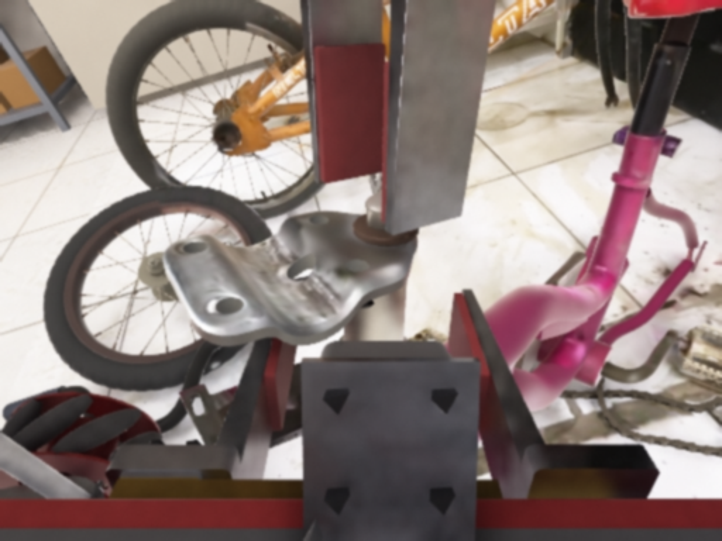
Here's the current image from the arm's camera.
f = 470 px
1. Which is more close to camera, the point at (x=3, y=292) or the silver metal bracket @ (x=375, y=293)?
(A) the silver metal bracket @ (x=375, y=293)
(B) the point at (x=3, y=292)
A
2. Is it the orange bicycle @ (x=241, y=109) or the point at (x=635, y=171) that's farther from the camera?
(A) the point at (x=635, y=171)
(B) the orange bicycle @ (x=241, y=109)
B
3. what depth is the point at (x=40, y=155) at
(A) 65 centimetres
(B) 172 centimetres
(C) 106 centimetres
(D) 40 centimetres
B
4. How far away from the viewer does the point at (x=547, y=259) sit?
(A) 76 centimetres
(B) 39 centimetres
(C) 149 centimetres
A
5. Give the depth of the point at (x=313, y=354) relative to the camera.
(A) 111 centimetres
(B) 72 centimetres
B
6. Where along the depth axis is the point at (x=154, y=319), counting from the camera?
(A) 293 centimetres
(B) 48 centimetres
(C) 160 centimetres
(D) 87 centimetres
D
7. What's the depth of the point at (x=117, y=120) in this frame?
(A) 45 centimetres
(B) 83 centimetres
B
